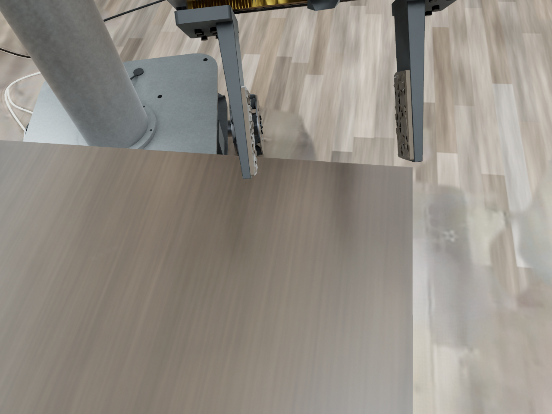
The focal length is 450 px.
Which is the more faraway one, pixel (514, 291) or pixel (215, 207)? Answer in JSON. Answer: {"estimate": "pixel (514, 291)"}
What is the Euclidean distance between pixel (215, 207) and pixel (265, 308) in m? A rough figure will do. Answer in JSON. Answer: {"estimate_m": 0.11}
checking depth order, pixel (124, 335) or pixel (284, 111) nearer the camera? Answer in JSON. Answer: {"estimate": "pixel (124, 335)"}
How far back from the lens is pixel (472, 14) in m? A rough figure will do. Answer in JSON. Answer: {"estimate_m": 1.71}
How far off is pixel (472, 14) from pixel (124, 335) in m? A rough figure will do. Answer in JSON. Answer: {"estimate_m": 1.80}
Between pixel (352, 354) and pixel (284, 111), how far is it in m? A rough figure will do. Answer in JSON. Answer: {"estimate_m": 1.26}
